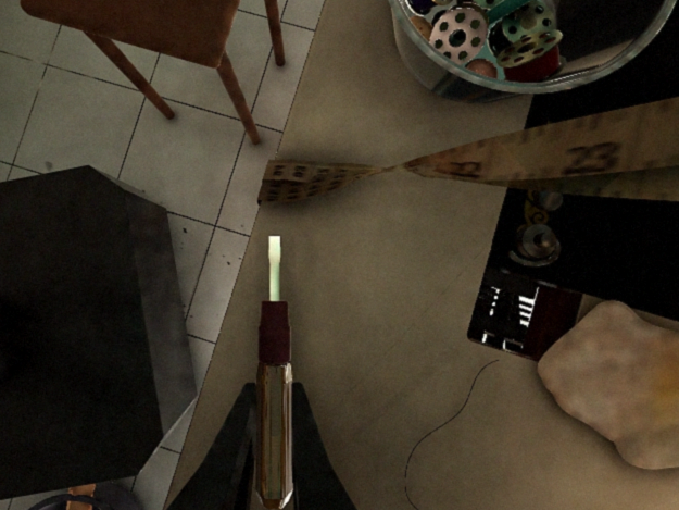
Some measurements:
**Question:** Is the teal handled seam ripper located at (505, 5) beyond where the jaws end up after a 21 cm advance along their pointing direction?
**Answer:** nope

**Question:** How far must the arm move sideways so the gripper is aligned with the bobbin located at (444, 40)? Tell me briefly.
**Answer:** From here, 6.8 cm to the right.

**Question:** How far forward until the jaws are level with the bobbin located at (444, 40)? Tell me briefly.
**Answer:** 9.0 cm or so.

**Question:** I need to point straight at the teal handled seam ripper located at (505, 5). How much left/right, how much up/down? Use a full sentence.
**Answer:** Move 9.0 cm to the right and 11.2 cm up to align with the teal handled seam ripper located at (505, 5).

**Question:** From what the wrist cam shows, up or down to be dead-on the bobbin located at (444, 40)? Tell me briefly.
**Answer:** The gripper should go up.

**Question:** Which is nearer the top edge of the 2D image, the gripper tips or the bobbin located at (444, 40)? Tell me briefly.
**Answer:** The bobbin located at (444, 40) is nearer the top of the 2D image than the gripper tips.

